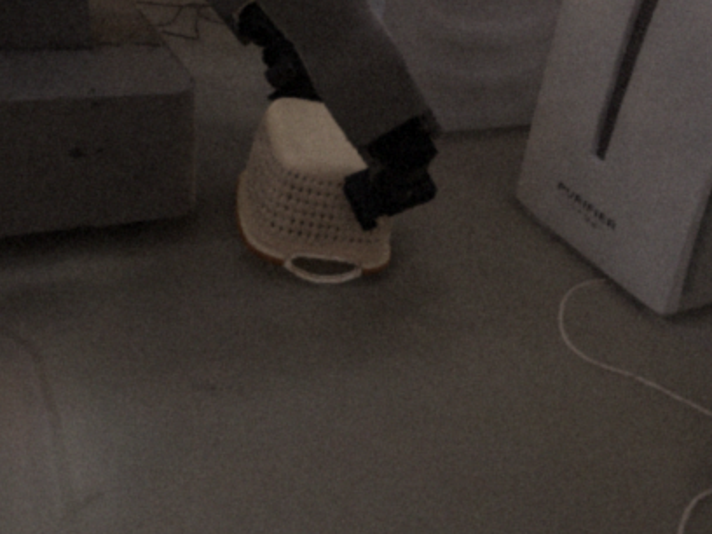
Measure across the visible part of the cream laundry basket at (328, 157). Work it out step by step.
True span ~ 26.7 cm
Opposite edges: (260, 125), (349, 280)
Span in pixels = sqrt((349 - 260)**2 + (280 - 125)**2) = 179 px
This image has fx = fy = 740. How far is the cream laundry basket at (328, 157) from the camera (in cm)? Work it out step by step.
Distance = focal length * true span / span in pixels = 740 * 26.7 / 179 = 110.4 cm
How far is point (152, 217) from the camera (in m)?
1.030
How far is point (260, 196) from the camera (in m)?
1.027
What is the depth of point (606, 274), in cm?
120.4
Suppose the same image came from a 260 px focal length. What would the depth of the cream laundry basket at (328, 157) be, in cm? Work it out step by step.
Distance = focal length * true span / span in pixels = 260 * 26.7 / 179 = 38.8 cm
